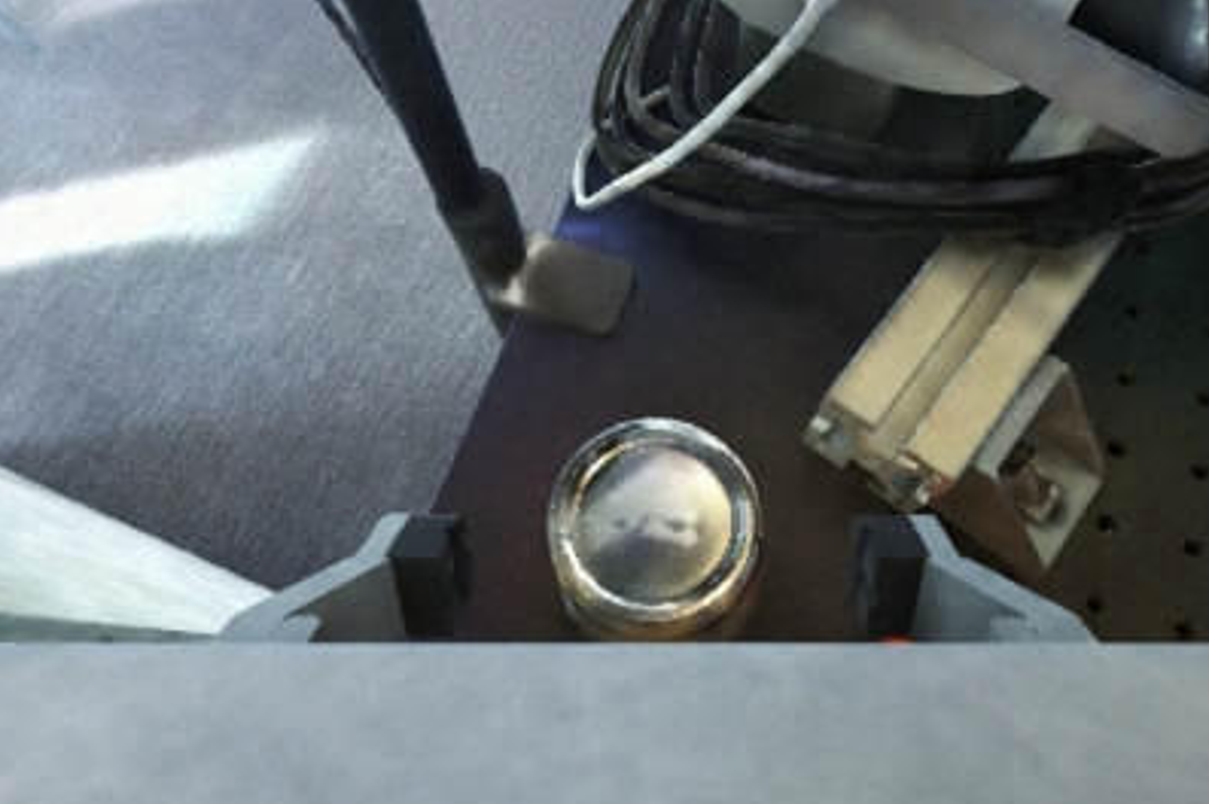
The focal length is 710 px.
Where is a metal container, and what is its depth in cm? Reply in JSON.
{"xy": [628, 513], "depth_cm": 16.0}
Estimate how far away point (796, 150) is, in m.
0.221
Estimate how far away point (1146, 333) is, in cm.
23.5
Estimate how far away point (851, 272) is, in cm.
25.7
